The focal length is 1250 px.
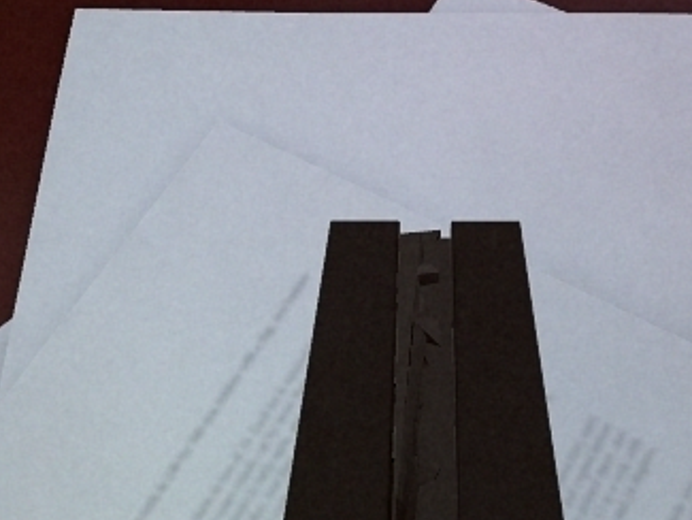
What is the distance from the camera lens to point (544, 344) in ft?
1.083

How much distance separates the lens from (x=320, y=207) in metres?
0.356

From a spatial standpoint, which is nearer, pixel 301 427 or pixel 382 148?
pixel 301 427

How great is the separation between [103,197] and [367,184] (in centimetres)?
7.6

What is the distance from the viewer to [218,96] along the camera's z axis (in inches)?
14.95

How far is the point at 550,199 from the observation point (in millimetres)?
355

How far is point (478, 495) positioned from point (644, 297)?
258 millimetres

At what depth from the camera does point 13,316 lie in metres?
0.347

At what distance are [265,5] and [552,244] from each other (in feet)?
0.418

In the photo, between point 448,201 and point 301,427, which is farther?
point 448,201

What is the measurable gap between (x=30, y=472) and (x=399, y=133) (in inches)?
5.49

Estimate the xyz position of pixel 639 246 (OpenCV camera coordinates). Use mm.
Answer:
(82, -4, 346)

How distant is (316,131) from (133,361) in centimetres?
8.8

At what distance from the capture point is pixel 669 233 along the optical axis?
34.7 centimetres

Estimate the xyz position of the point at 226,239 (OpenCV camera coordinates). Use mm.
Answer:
(-33, -6, 352)

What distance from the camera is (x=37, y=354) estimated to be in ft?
1.109

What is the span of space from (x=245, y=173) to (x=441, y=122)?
0.196 feet

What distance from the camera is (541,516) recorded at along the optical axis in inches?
3.47

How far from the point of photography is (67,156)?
0.372m

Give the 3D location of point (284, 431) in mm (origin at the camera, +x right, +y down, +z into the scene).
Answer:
(-16, 44, 323)
